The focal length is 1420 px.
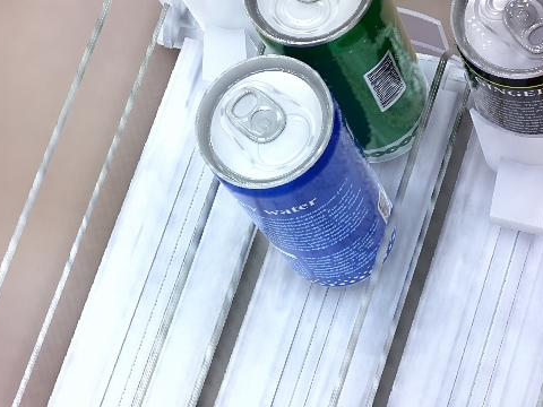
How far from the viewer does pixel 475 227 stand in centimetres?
61.5

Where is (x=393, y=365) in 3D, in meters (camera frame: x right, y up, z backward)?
(0.052, -0.070, -0.613)

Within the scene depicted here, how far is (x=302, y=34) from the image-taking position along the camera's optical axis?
52.3 centimetres

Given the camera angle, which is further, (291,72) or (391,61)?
(391,61)

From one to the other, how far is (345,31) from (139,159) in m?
0.182

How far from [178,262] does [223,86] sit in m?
0.143

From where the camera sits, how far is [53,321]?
26.11 inches

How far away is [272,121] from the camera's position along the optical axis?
20.21 inches

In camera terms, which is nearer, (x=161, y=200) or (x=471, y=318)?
(x=471, y=318)

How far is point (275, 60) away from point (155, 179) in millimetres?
160

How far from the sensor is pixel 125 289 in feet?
2.128

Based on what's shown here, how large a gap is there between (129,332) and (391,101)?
0.163 m

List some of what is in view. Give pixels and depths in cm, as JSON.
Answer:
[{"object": "blue water can", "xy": [321, 195], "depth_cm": 52.3}]

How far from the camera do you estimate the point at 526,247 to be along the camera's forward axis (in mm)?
606

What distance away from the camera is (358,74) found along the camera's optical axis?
547mm

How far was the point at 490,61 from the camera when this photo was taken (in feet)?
1.696

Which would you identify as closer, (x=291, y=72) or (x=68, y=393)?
(x=291, y=72)

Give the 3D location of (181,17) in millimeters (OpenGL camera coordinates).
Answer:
(-43, 89, -682)
